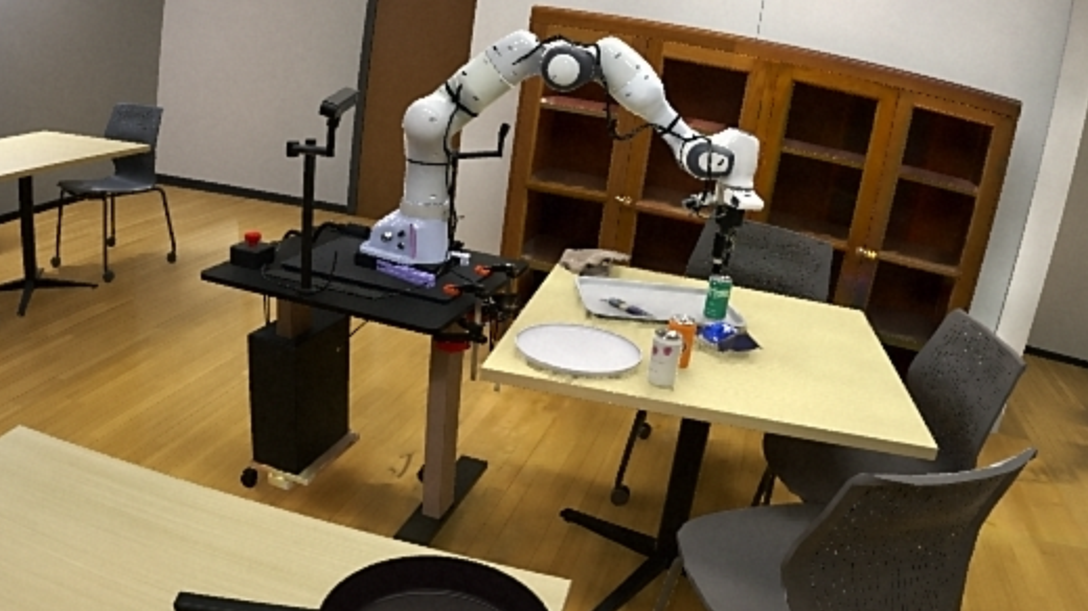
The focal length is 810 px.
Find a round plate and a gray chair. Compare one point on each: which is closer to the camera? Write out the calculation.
Round plate: at (549, 346), depth ≈ 167.8 cm
Gray chair: at (760, 578), depth ≈ 152.2 cm
Depths: 152.2 < 167.8
Closer to the camera: gray chair
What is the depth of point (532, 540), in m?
2.238
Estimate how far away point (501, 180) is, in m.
3.486
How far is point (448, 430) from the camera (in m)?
2.025
